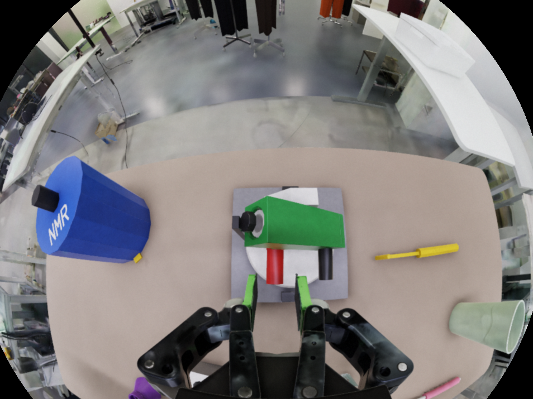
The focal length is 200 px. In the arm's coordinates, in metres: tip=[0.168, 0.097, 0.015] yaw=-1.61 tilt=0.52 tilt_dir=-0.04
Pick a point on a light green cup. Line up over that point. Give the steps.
Light green cup: pixel (463, 311)
Going straight down, the gripper lands at: (274, 278)
Gap right in the image ≈ 0.372 m
Gap up in the image ≈ -0.093 m
Image right, in the arm's axes = (cos(yaw), sin(yaw)) = (cos(-1.61), sin(-1.61)) = (-0.039, -0.999)
Image up, in the arm's axes = (-sin(yaw), cos(yaw)) = (0.999, -0.039)
Move = gap right × image right + gap up × image up = 0.372 × (-0.039, -0.999) + (-0.093) × (0.999, -0.039) = (-0.107, -0.368) m
Goal = tip + move = (0.168, 0.097) + (-0.107, -0.368) = (0.061, -0.271) m
Length of the move = √((-0.107)² + (-0.368)²) = 0.383 m
Lined up before the move (within 0.02 m)? 0.383 ≥ 0.02, so no
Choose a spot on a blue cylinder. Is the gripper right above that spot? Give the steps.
Blue cylinder: pixel (92, 210)
Going straight down, the gripper lands at: (274, 278)
Gap right in the image ≈ -0.214 m
Gap up in the image ≈ 0.066 m
Image right, in the arm's axes = (cos(yaw), sin(yaw)) = (cos(-1.61), sin(-1.61)) = (-0.039, -0.999)
Image up, in the arm's axes = (-sin(yaw), cos(yaw)) = (0.999, -0.039)
Move = gap right × image right + gap up × image up = -0.214 × (-0.039, -0.999) + 0.066 × (0.999, -0.039) = (0.074, 0.211) m
Goal = tip + move = (0.168, 0.097) + (0.074, 0.211) = (0.242, 0.308) m
Length of the move = √(0.074² + 0.211²) = 0.224 m
Lined up (within 0.02 m)? 0.224 ≥ 0.02, so no
